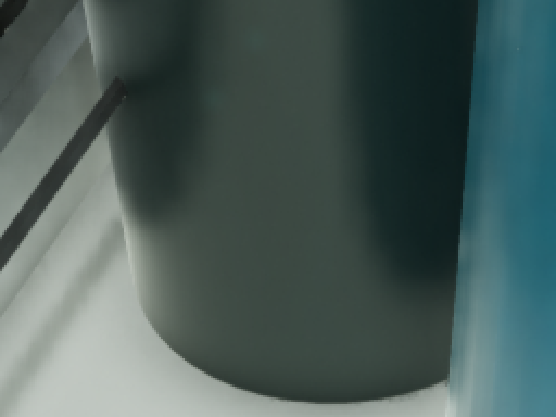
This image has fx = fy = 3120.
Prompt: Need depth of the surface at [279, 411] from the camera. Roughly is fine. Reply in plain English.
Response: Looks like 37 cm.

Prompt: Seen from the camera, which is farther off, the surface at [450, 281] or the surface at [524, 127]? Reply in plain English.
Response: That's the surface at [450, 281].

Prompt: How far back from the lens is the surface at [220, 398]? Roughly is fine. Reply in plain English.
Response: Looks like 37 cm.

